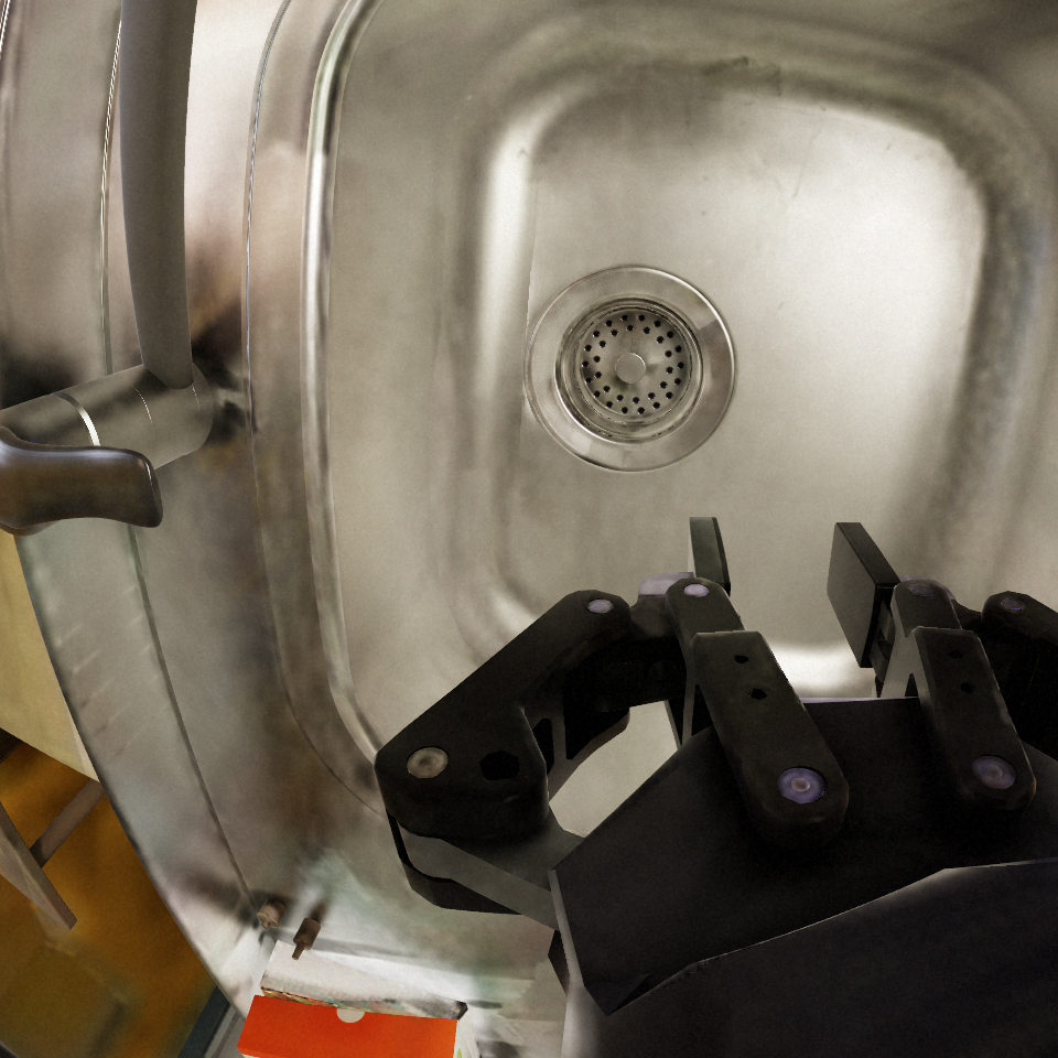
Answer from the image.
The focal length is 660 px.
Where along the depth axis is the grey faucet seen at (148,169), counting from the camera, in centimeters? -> 12.7
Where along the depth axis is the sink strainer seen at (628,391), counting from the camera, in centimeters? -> 39.5
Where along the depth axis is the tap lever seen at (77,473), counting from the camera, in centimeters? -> 12.5
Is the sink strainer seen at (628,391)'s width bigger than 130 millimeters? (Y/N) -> N
